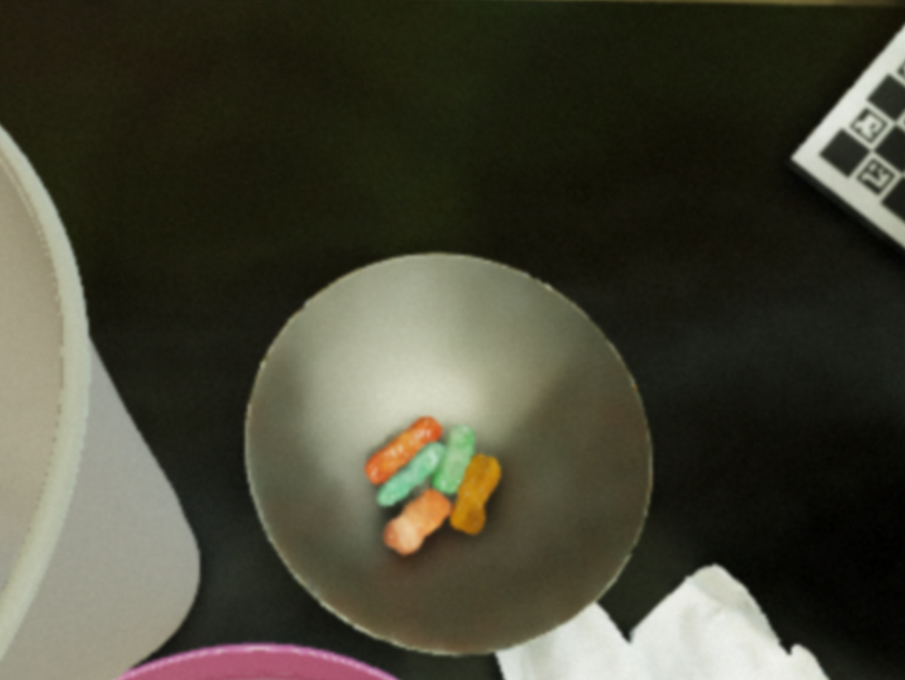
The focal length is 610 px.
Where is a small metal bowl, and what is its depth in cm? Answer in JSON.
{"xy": [572, 446], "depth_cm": 22.2}
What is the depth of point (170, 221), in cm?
25.2
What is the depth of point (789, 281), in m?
0.301
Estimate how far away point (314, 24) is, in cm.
30.1
